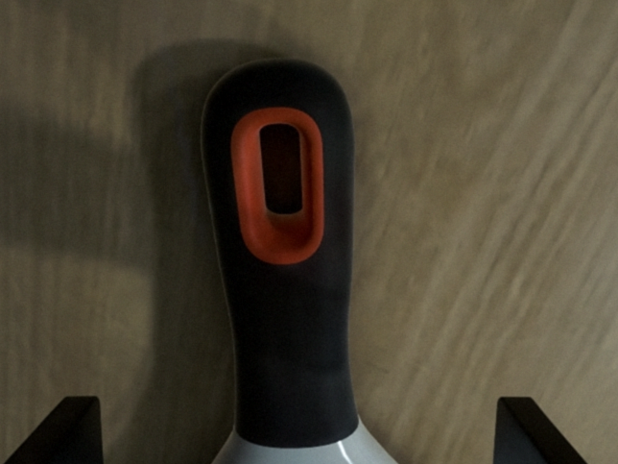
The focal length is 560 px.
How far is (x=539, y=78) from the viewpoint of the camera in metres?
0.148

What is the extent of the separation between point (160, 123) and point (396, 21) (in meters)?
0.067

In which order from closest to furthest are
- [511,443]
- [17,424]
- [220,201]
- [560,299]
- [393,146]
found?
[511,443], [220,201], [393,146], [560,299], [17,424]

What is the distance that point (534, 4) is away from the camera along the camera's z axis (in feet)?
0.460

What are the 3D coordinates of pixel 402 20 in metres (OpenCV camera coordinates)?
(0.023, -0.053, 0.142)

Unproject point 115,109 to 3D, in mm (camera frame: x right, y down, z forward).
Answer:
(-52, -33, 151)

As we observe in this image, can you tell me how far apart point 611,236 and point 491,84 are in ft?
0.198

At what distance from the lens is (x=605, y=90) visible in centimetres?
14.9

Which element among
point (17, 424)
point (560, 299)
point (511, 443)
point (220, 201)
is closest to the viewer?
point (511, 443)

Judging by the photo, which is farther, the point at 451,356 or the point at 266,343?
the point at 451,356

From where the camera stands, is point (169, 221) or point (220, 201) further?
point (169, 221)

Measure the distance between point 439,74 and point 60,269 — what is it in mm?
123

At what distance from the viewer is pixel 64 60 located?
14.5cm

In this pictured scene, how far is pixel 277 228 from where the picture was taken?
0.475 ft

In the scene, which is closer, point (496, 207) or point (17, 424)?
point (496, 207)

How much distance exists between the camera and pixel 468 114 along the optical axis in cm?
15.2

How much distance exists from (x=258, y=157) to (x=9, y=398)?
0.426 ft

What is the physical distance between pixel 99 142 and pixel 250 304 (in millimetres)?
62

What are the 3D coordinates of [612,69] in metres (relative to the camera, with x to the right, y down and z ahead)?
(0.078, -0.042, 0.147)

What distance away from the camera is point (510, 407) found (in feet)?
0.376

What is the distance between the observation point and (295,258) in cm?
13.8

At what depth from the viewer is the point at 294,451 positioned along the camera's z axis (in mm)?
157
